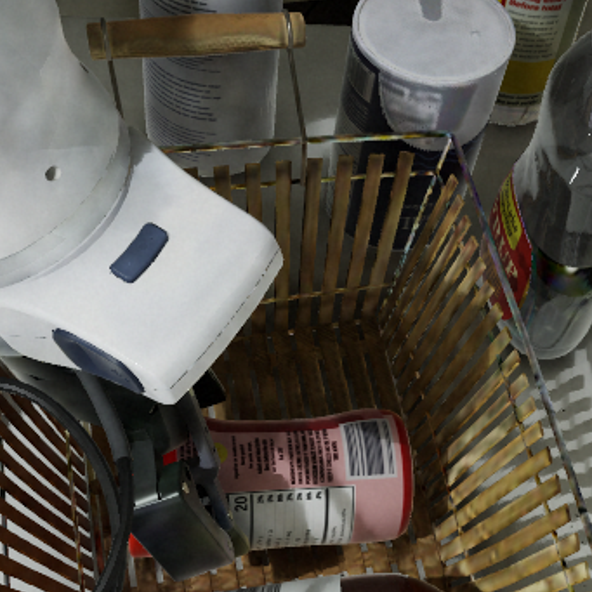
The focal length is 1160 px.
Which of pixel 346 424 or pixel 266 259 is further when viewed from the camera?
pixel 346 424

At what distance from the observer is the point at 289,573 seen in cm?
56.0

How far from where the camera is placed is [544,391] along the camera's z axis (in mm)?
522

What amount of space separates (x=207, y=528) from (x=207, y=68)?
30.3cm

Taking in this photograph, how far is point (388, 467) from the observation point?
528 mm

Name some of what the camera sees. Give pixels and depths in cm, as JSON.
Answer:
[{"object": "clear bottle", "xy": [559, 283], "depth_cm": 60.6}, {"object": "canister", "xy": [450, 59], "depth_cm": 60.6}]

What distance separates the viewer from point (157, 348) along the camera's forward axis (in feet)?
1.14

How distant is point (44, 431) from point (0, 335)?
0.19m

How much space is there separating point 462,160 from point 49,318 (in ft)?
1.02

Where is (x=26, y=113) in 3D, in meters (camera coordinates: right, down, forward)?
(-0.074, -0.050, 0.330)

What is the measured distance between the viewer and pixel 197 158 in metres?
0.71

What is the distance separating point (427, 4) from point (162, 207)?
31.2 cm

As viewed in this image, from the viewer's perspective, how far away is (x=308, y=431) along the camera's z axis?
0.54 metres

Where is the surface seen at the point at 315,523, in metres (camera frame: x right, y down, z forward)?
(0.009, 0.105, 0.528)

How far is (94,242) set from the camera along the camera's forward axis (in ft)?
1.19

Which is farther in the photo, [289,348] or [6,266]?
[289,348]

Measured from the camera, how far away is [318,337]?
2.141ft

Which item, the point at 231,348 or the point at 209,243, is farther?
the point at 231,348
